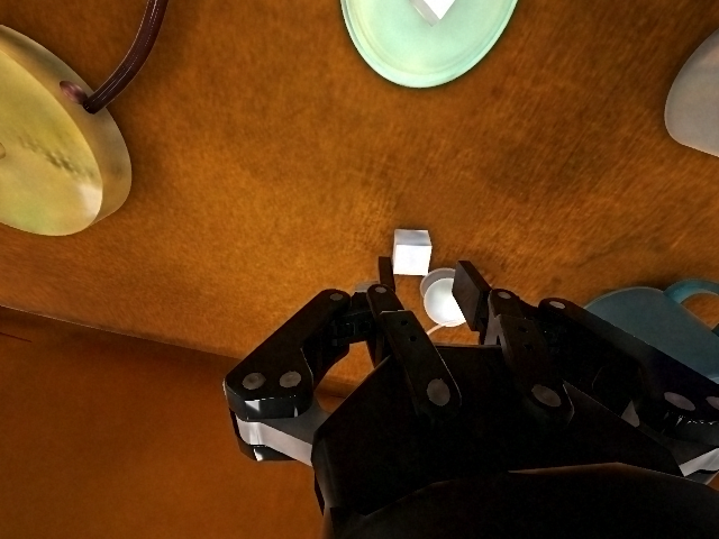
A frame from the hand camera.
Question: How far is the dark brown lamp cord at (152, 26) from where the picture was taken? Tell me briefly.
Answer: Around 14.0 centimetres.

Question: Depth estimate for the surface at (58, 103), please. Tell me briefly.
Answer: Roughly 15.2 centimetres from the viewpoint.

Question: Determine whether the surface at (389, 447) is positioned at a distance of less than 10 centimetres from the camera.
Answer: yes

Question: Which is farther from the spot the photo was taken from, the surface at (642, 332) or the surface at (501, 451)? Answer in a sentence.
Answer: The surface at (642, 332) is more distant.

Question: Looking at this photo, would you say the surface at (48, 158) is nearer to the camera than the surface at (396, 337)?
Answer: no

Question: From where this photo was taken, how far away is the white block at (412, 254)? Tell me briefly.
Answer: Maybe 20.1 centimetres.

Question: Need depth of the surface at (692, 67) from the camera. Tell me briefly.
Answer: About 14.9 centimetres.

